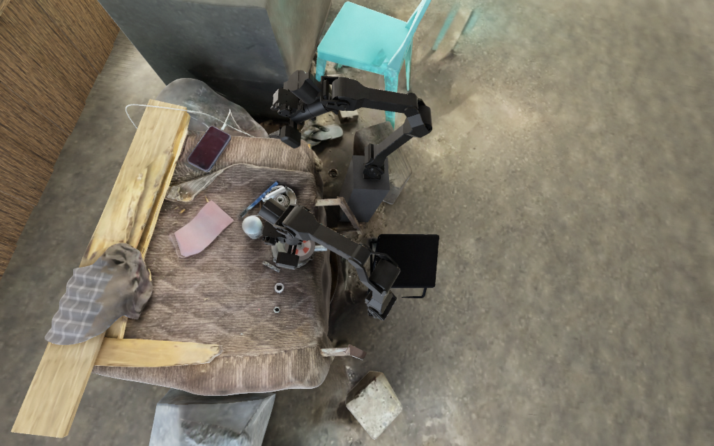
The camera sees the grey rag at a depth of 3.1ft.
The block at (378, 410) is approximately 0.6ft in width.
